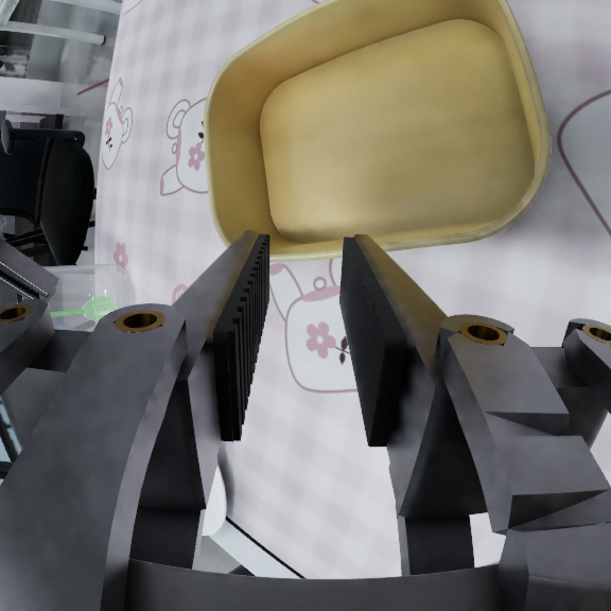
Ignoring sideways offset, point (311, 106) is ahead of the fingertips along the tool axis by 125 mm.
To reach point (275, 404), the hand has to go left.
The lateral and vertical move bringing the gripper in line with point (471, 207) is 74 mm to the right and 13 mm up.
The range from the camera to point (471, 207) is 159 mm.
To line the gripper up with point (311, 106), it needs to move 4 mm to the right.
Along the gripper's pointing direction, point (275, 404) lies ahead of the fingertips by 111 mm.
